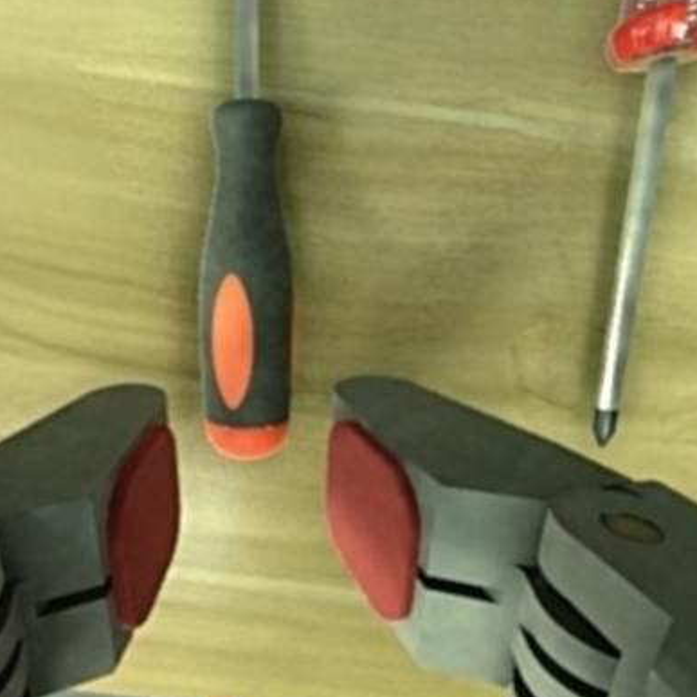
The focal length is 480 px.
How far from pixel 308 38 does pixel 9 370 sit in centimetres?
12.0

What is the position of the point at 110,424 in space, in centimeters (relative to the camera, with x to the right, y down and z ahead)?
(-4.6, 1.4, 8.0)

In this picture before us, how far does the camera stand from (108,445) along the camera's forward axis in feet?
0.238

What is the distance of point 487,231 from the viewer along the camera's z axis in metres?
0.147

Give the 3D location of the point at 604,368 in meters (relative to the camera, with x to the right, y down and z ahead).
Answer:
(0.061, 0.006, 0.151)

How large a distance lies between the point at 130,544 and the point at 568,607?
60 mm

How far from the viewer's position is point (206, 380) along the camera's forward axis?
114mm

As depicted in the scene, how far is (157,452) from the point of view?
3.17 inches

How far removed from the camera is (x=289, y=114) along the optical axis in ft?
0.413

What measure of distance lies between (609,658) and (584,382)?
111 millimetres

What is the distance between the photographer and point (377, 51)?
0.425ft

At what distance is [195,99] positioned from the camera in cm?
11.8

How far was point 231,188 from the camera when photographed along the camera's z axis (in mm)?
108

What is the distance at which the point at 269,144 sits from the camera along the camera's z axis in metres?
0.111

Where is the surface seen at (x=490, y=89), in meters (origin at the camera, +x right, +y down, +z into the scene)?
(0.031, -0.066, 0.139)

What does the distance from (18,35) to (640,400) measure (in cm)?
20.0
